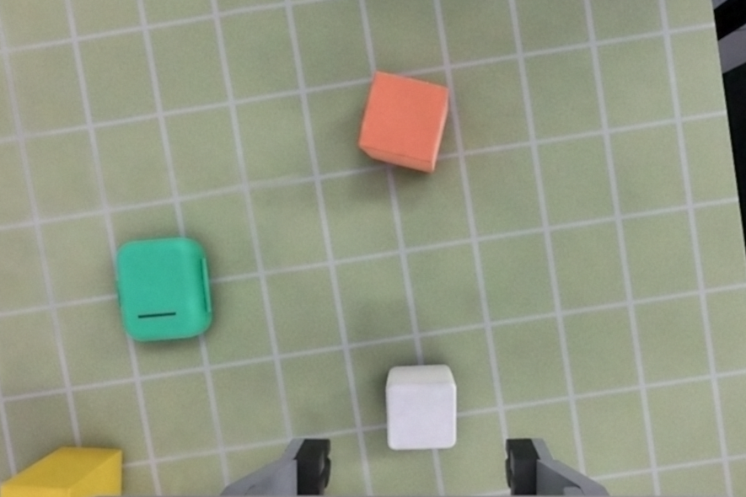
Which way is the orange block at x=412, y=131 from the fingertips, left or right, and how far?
0.003 m left
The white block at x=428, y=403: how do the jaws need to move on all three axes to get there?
0.004 m right; 0.007 m up; 0.028 m forward
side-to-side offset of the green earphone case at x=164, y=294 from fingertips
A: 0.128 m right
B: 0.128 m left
B: 0.128 m left
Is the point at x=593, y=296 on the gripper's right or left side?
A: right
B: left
A: right
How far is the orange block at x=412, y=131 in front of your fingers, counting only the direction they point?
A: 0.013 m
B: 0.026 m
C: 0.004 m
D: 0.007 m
B: 0.026 m
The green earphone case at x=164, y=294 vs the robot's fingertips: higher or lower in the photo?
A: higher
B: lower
A: higher
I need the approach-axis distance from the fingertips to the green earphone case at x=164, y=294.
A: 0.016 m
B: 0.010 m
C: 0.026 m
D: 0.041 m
D: 0.041 m
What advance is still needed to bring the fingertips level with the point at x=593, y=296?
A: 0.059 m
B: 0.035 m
A: 0.059 m
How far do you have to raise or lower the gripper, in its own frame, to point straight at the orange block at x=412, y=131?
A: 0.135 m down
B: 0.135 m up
B: 0.135 m up
